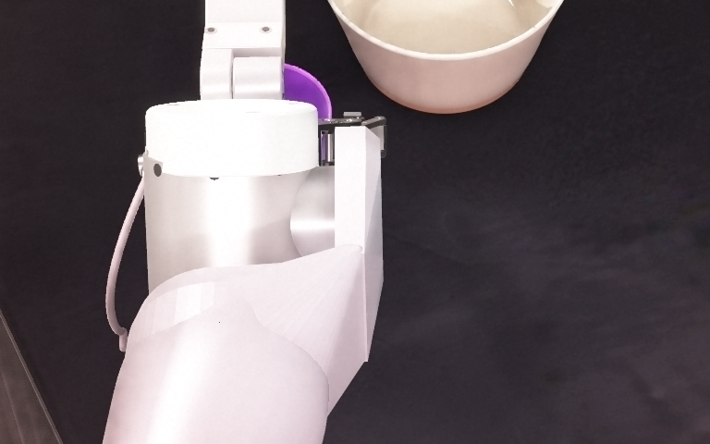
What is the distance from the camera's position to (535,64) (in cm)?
106.5

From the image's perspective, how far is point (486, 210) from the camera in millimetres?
1014

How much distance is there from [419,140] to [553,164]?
0.071m

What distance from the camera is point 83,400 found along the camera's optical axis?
3.148 feet

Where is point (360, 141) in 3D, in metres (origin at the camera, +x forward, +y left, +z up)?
(0.676, -0.002, 0.028)

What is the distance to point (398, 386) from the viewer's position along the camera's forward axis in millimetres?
959

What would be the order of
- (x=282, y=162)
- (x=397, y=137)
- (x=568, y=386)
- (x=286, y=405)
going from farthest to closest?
(x=397, y=137) → (x=568, y=386) → (x=282, y=162) → (x=286, y=405)

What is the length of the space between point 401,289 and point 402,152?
0.278 feet

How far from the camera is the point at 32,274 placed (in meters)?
1.000

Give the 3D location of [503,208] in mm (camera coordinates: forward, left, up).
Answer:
(1014, -76, 7)

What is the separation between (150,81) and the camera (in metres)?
1.066

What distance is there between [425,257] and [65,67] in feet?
0.756

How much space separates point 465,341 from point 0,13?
1.082 ft

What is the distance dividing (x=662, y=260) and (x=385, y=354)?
149mm

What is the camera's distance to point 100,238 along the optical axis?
3.317ft

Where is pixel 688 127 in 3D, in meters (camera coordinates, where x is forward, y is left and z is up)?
(1.039, -0.175, 0.050)

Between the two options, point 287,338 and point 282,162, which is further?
point 282,162

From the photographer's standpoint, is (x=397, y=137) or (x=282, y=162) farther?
(x=397, y=137)

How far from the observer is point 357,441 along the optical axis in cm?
94.3

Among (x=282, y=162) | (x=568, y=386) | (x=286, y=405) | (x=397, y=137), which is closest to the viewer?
(x=286, y=405)

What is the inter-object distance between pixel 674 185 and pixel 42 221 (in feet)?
1.071

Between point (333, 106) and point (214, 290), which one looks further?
point (333, 106)

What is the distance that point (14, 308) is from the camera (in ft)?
3.246
